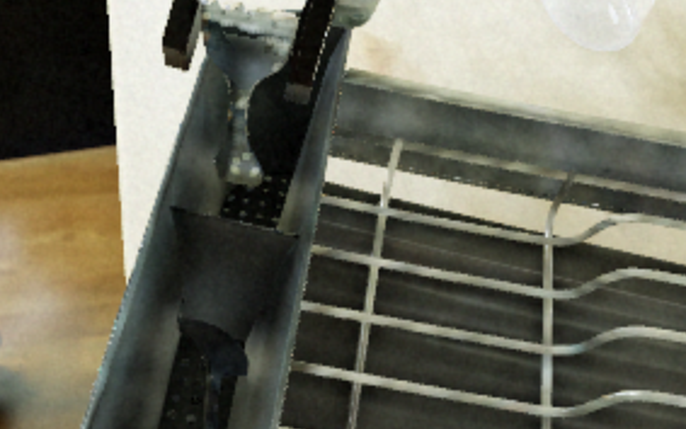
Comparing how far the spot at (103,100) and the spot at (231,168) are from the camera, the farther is the spot at (103,100).
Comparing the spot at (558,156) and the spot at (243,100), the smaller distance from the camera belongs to the spot at (243,100).
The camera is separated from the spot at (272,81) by 0.374 meters.
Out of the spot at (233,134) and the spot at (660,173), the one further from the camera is the spot at (660,173).
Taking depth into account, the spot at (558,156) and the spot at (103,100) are 1.279 meters apart.
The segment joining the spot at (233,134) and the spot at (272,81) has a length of 0.080 meters.
